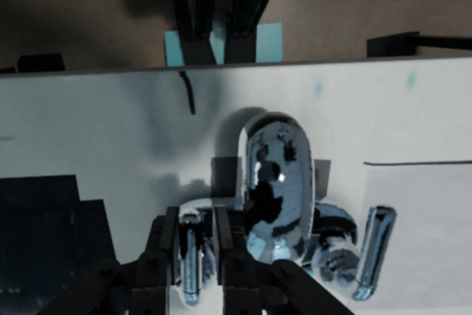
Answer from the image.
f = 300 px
Operator: For a straight-on approach to the surface at column 384, row 66, what lateral and vertical repositioning does the gripper need first in cm? Count left and up as positive.
Robot: (-11.3, 7.8)
Operator: For a straight-on approach to the surface at column 387, row 142, what lateral and vertical repositioning does the gripper need first in cm? Use signs: + is left and up.
Robot: (-12.7, 3.0)
Operator: For a straight-on approach to the surface at column 22, row 247, what lateral and vertical repositioning does the gripper need first in cm? Count left and up as positive.
Robot: (13.7, -5.7)
Operator: Can you tell how far the surface at column 384, row 66 is from the camera in cm?
Robot: 18.2
Operator: Distance the end effector must still advance to draw even with the surface at column 387, row 142 in cm?
Robot: 5.2
